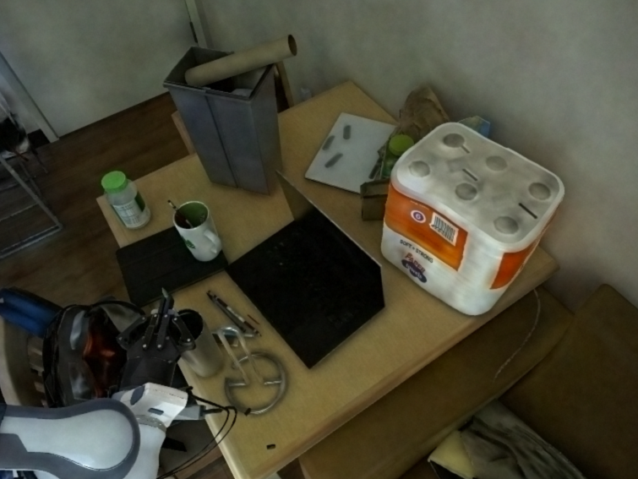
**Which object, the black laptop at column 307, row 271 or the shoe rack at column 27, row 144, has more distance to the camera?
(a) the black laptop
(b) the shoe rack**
(b) the shoe rack

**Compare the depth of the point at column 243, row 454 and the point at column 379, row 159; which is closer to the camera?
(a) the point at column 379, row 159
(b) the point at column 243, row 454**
(b) the point at column 243, row 454

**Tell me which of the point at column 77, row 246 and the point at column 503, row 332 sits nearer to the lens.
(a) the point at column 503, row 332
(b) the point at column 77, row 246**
(a) the point at column 503, row 332

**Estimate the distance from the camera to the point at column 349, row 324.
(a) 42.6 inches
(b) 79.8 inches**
(a) 42.6 inches

